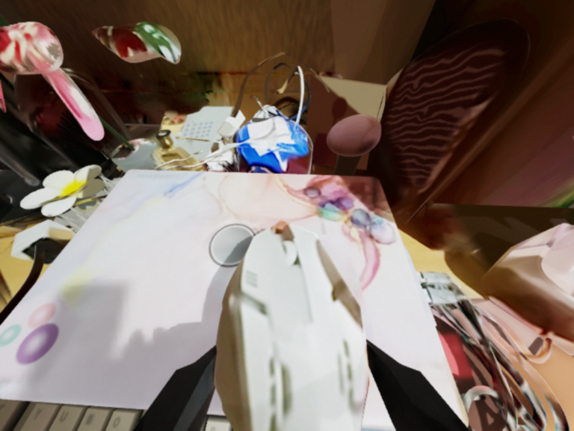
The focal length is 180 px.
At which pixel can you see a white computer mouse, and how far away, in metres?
[297,290], 0.100 metres

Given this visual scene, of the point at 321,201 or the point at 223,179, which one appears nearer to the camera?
the point at 321,201

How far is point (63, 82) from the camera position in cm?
17.8

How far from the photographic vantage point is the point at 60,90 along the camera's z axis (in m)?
0.182

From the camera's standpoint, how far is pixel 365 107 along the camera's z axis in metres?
0.261

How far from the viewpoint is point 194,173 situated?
0.803 ft

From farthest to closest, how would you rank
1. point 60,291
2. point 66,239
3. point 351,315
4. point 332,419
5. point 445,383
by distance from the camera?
point 66,239 > point 60,291 > point 445,383 > point 351,315 > point 332,419

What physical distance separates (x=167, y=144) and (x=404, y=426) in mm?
348

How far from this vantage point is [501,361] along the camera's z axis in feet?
0.506

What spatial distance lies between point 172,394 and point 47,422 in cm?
15.9

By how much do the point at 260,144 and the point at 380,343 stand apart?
22.7cm

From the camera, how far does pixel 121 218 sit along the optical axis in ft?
0.666

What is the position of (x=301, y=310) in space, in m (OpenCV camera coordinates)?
(0.007, 0.048, 0.092)

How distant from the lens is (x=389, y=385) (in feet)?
0.256

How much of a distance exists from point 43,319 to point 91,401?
0.081m

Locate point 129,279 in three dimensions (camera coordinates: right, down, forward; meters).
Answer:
(-0.140, 0.057, 0.164)

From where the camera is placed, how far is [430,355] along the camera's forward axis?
13.2cm

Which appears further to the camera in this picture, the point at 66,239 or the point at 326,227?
the point at 66,239

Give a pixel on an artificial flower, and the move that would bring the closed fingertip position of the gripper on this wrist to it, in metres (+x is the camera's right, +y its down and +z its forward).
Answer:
[22, 53], offset (-0.229, -0.212, 0.040)
